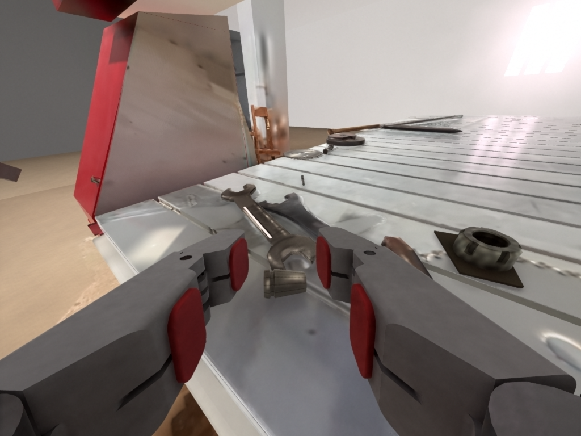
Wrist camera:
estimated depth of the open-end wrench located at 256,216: 0.261 m.
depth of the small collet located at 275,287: 0.150 m.
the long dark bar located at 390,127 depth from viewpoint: 1.016 m.
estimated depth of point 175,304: 0.069 m.
